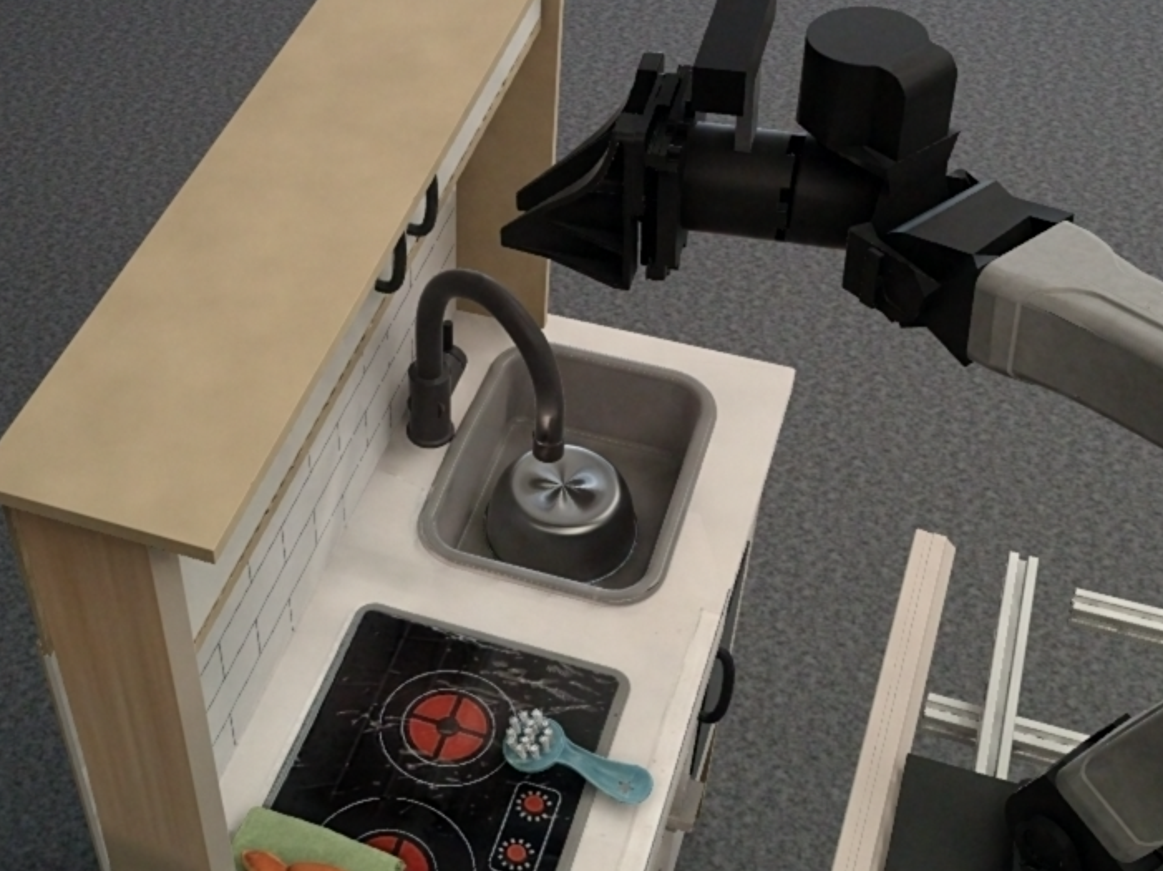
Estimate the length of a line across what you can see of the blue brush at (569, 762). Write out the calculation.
True span ≈ 9.3 cm
Edges: (509, 728), (640, 802)
Apparent span = sqrt((640 - 509)^2 + (802 - 728)^2) = 150 px
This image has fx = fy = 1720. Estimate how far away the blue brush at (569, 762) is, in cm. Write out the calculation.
Depth = focal length * true span / apparent span = 1720 * 9.3 / 150 = 106.6 cm
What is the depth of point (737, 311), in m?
2.355
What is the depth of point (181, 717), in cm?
81.5
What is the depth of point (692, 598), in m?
1.207
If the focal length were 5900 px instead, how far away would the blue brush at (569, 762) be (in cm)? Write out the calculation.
Depth = focal length * true span / apparent span = 5900 * 9.3 / 150 = 365.8 cm
